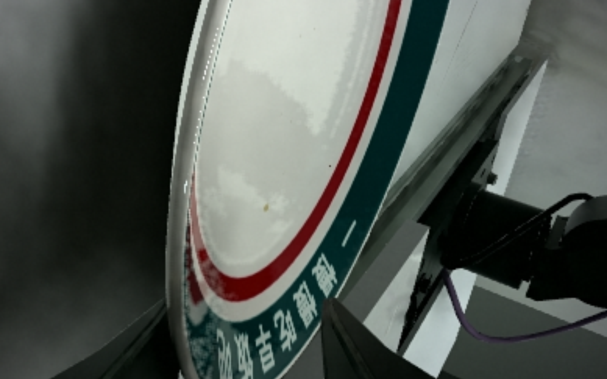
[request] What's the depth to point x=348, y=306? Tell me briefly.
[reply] It's 33.5 cm away.
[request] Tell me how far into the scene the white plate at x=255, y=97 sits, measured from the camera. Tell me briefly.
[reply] I'd estimate 16.7 cm.
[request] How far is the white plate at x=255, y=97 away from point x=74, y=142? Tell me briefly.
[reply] Roughly 5.1 cm.
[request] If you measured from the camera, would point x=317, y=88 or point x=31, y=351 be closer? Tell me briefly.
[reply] That's point x=31, y=351.
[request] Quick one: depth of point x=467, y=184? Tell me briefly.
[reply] I'd estimate 49.5 cm.
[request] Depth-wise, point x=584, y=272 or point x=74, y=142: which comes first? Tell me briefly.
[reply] It looks like point x=74, y=142 is nearer.
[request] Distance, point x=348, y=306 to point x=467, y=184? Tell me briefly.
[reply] I get 19.9 cm.
